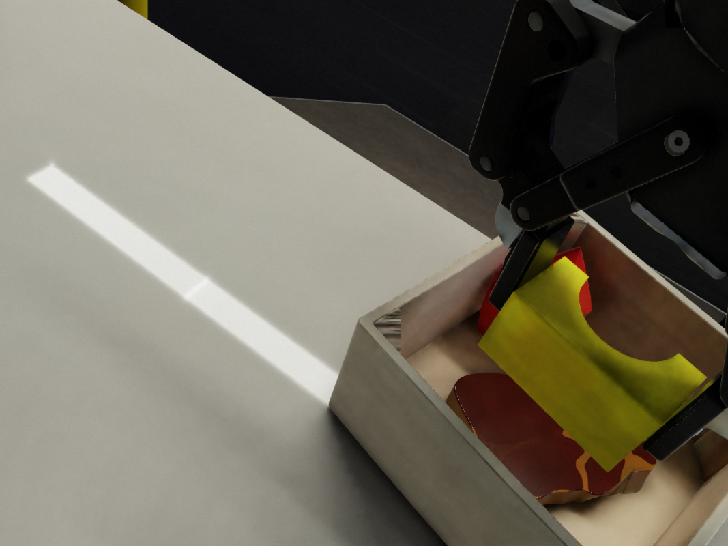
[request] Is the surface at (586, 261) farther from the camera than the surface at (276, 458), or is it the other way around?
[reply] The surface at (586, 261)
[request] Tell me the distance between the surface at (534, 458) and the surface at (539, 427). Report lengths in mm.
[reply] 15mm
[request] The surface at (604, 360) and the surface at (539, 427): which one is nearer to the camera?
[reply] The surface at (604, 360)
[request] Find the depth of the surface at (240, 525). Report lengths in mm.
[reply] 276mm
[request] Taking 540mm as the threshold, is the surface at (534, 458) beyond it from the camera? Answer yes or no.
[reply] No
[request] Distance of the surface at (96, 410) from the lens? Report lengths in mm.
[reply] 292mm
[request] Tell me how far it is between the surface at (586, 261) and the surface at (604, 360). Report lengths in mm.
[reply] 121mm
